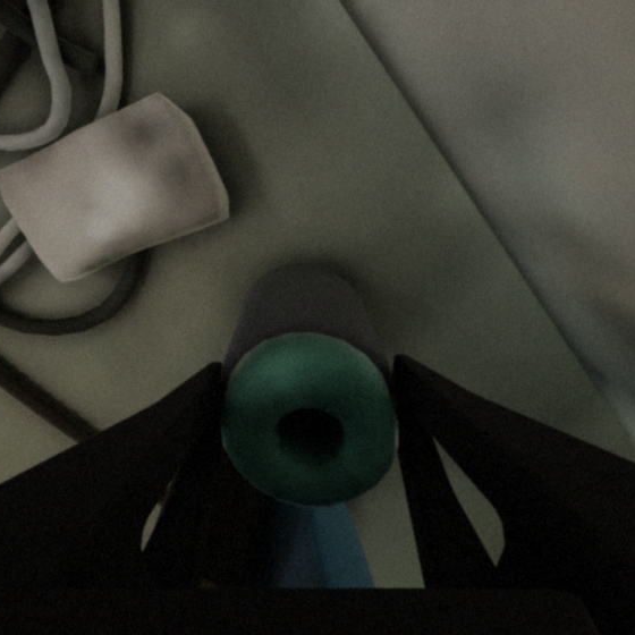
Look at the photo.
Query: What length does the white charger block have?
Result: 7.3 centimetres
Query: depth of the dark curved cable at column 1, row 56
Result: 16.9 centimetres
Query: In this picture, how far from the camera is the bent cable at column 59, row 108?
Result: 16.7 centimetres
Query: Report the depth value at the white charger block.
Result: 15.7 centimetres
